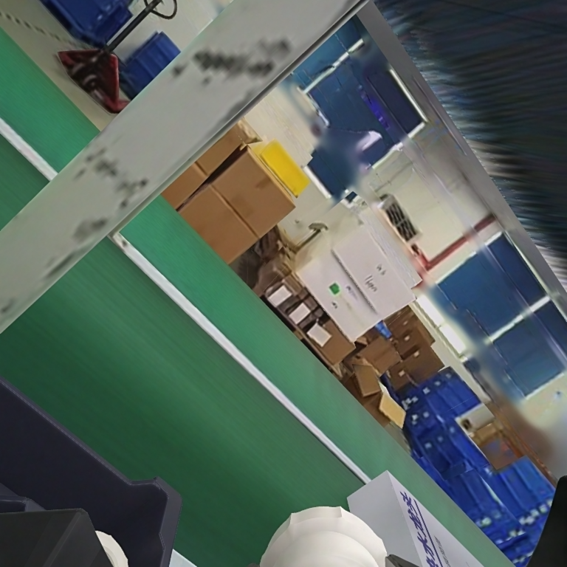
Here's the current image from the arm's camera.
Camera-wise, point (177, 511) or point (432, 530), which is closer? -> point (177, 511)
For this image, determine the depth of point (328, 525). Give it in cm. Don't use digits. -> fifteen centimetres
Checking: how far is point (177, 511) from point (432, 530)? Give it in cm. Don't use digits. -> sixty-one centimetres
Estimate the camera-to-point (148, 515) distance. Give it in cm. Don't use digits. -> thirty-three centimetres
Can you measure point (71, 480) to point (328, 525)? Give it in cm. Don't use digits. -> twenty-four centimetres
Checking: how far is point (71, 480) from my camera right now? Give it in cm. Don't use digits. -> thirty-two centimetres
